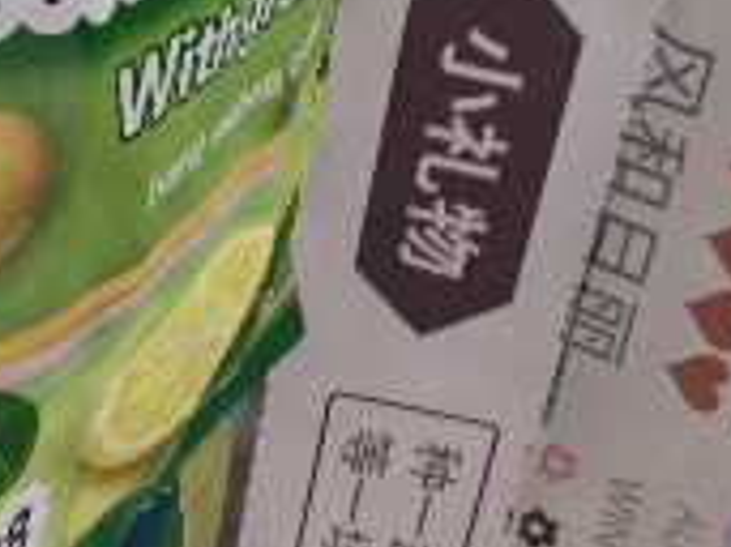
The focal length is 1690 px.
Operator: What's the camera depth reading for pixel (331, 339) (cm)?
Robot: 36.6 cm
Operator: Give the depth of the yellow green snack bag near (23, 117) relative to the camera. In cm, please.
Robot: 15.4 cm
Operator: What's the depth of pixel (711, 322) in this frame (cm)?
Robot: 33.8 cm
